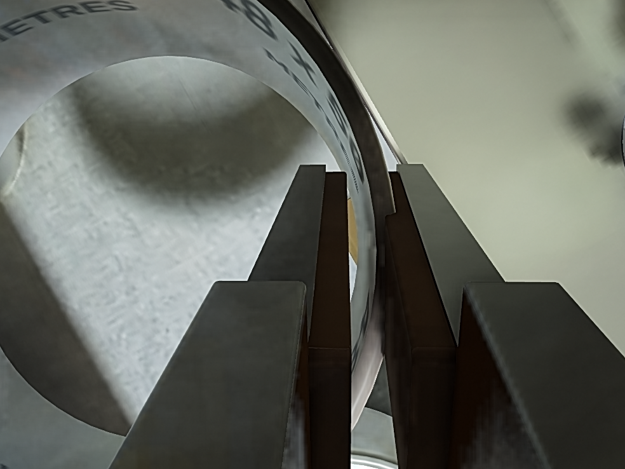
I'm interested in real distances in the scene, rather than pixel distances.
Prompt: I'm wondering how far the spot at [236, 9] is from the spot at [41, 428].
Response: 8.2 centimeters

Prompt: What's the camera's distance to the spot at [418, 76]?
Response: 19.9 centimeters

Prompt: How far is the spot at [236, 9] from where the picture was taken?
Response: 7.6 centimeters

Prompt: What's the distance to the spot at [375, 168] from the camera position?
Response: 6.5 centimeters

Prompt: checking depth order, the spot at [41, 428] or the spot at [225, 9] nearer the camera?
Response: the spot at [225, 9]

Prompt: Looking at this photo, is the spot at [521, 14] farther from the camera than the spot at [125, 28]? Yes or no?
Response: yes

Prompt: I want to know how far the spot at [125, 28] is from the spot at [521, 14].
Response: 14.9 centimeters

